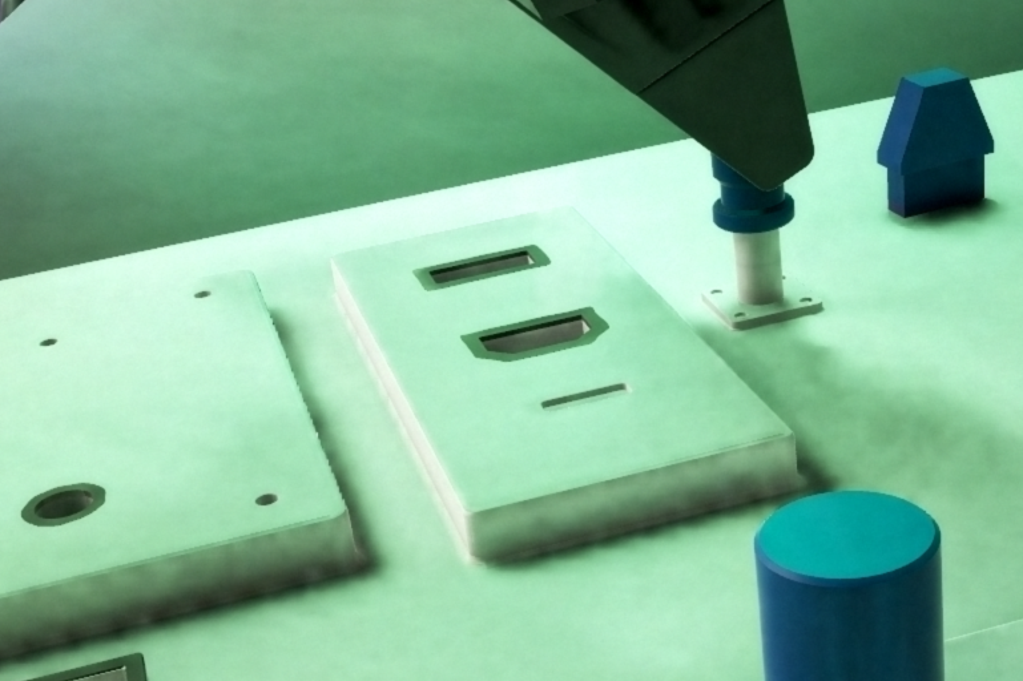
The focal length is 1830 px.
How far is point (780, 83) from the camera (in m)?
0.298
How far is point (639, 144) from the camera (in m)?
0.446
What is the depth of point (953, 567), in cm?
24.4
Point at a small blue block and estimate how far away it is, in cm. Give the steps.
Position in the image: (939, 108)
Endpoints: (916, 73), (948, 207)
Apparent span = √((948 - 916)² + (207 - 73)²) = 138 px
Physical span ≈ 2.7 cm
Depth = focal length × physical span / apparent span = 1830 × 2.7 / 138 = 35.8 cm
